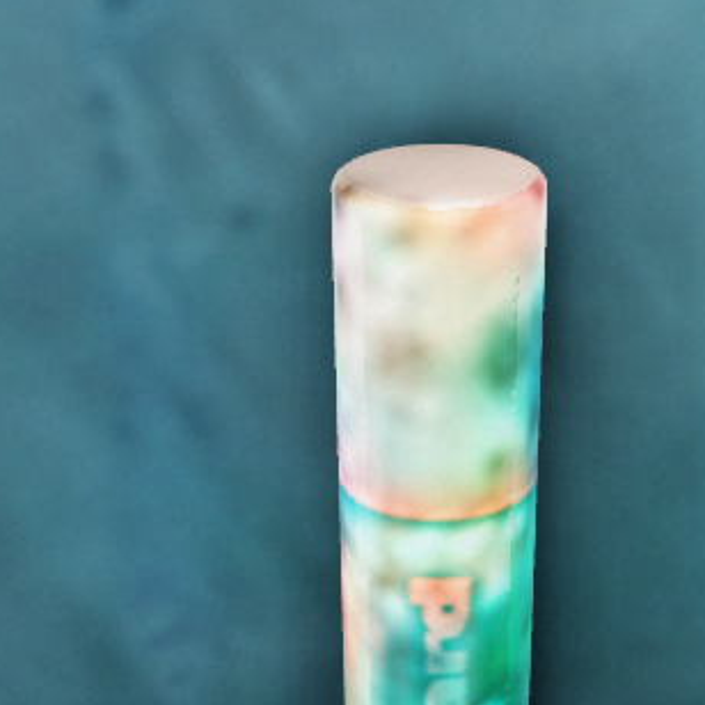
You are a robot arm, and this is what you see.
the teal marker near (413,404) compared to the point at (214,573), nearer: The teal marker near (413,404)
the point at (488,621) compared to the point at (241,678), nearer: The point at (488,621)
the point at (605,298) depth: 14.2 cm
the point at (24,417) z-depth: 14.8 cm
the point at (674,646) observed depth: 15.6 cm
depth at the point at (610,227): 14.0 cm
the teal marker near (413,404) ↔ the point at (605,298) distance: 2.4 cm
